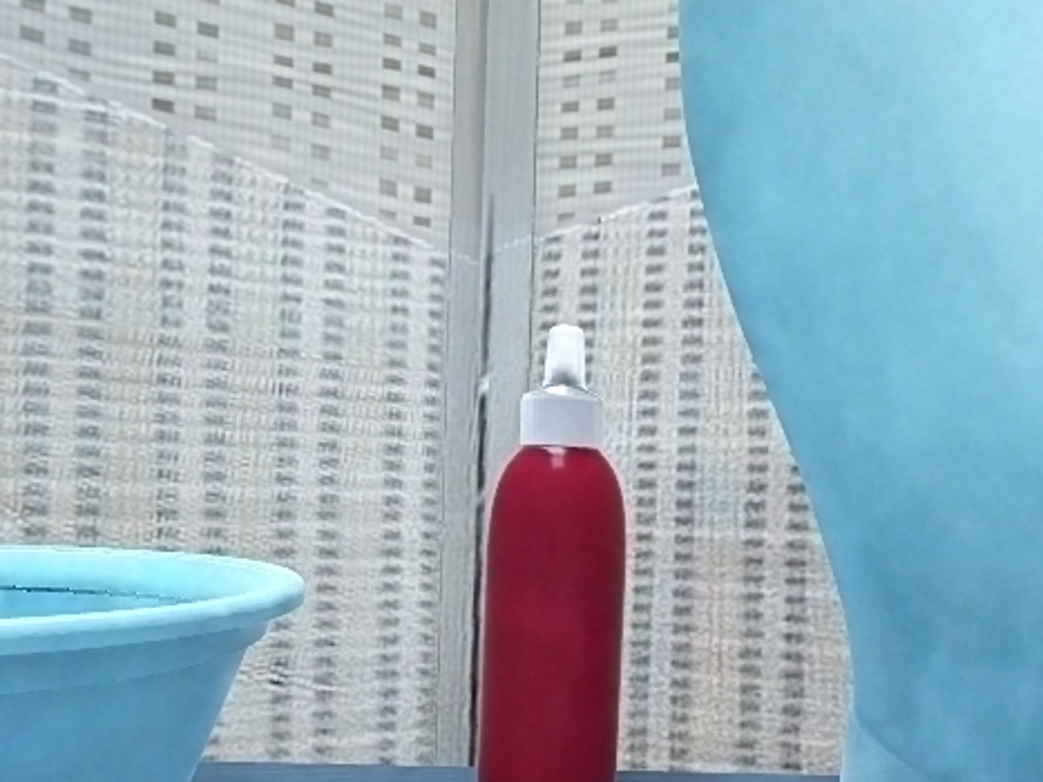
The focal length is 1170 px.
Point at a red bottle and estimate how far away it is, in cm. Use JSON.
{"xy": [525, 704], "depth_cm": 42.7}
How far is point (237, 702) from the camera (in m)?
0.683
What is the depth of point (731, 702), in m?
0.694
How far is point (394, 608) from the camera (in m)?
0.730
